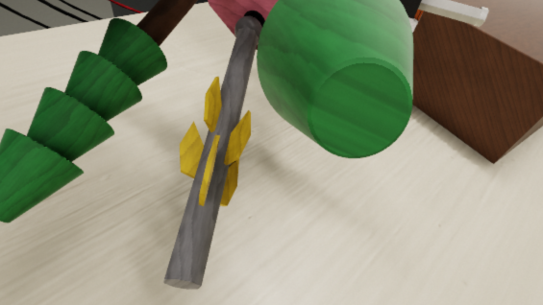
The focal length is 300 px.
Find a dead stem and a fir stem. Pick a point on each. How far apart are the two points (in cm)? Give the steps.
Dead stem: at (194, 229), depth ~ 8.8 cm
Fir stem: at (314, 43), depth ~ 2.9 cm
Offset in the image plane ~ 4.0 cm
Depth offset = 8.8 - 2.9 = 5.9 cm
Total distance = sqrt(offset in the image plane**2 + depth offset**2) = sqrt(4.0**2 + 5.9**2) = 7.1 cm
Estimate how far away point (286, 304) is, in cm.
15.5
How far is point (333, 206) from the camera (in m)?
0.200
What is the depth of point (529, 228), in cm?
22.0
